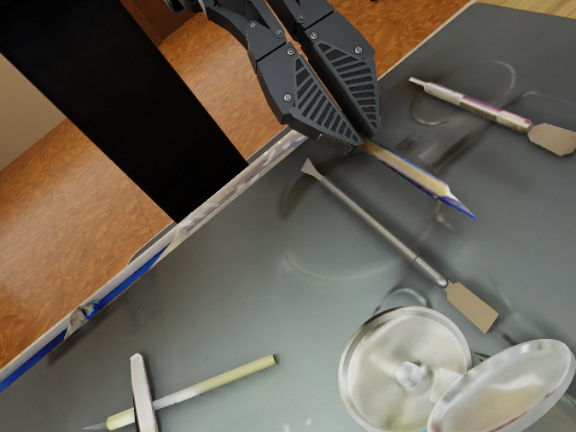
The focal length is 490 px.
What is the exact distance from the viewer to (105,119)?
657 mm

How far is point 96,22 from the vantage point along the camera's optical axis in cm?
60.0

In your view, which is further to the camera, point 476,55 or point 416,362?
point 476,55

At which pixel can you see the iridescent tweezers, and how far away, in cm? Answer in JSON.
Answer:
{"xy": [444, 193], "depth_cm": 24.3}

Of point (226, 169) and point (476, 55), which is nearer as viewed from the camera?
point (476, 55)

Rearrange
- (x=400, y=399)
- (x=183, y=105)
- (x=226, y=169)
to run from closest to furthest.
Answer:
(x=400, y=399)
(x=183, y=105)
(x=226, y=169)

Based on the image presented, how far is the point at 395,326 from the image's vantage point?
0.141 meters

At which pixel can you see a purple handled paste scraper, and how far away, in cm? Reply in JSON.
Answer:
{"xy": [543, 134], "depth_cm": 26.5}

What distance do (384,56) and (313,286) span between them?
1.619m

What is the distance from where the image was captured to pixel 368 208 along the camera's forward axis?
302 mm

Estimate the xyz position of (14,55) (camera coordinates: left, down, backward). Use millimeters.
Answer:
(319, -188, -579)

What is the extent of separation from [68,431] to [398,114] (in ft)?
0.981

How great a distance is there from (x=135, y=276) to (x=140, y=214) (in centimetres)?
143.8

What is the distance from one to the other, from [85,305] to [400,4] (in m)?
1.816

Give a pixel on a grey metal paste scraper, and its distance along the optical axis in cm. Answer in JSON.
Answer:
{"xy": [477, 306], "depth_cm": 22.0}

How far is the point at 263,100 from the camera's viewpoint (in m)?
1.993

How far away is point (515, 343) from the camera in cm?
20.8

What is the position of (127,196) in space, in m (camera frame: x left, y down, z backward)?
(0.664, -0.080, -2.046)

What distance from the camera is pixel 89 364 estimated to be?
0.340 metres

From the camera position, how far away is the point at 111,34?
24.13 inches

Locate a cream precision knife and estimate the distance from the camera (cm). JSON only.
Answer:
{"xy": [198, 388], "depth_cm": 26.8}
